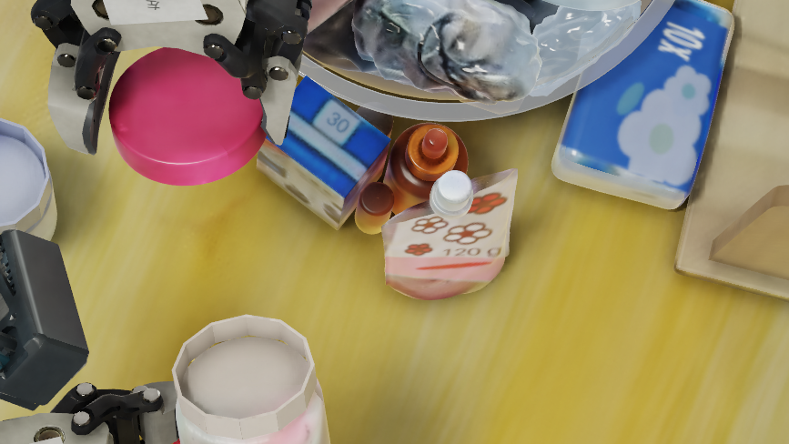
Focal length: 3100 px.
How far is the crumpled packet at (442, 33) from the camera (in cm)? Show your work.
Actual span ~ 9.1 cm
Opposite edges: (354, 9), (541, 60)
Span in pixels = sqrt((541 - 354)**2 + (60 - 9)**2) = 194 px
Depth = focal length * actual span / span in pixels = 3100 * 9.1 / 194 = 145.4 cm
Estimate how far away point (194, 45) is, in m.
1.207
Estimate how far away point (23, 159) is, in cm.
144.5
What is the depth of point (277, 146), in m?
1.451
